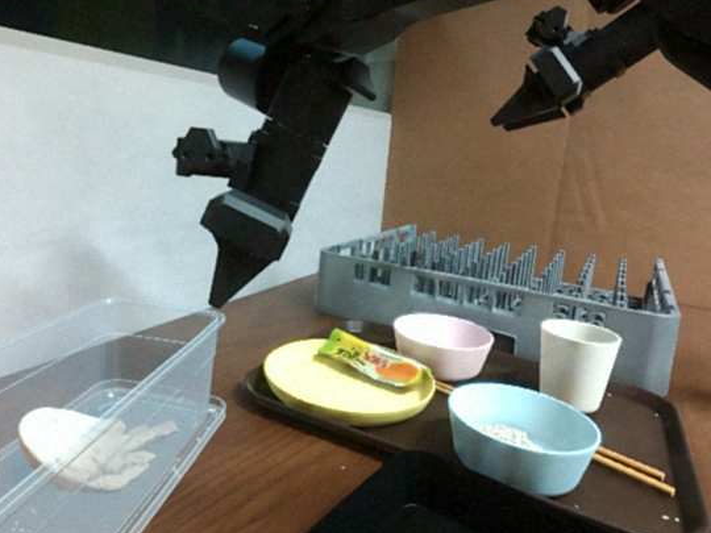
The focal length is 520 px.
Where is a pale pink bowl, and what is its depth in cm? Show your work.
Position in the image: (458, 361)
Edges: (397, 347), (489, 347)
Apparent size = 489 - 397 = 92 px
Physical size ≈ 10.6 cm
Depth = focal length * physical size / apparent size = 520 * 10.6 / 92 = 59.9 cm
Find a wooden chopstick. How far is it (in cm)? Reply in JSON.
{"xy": [640, 478], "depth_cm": 44.1}
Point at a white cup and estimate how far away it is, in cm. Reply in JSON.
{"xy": [566, 366], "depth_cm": 54.8}
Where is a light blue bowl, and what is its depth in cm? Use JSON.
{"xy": [578, 432], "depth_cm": 45.5}
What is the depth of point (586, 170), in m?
1.124
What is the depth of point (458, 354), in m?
0.598
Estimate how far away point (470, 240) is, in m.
1.280
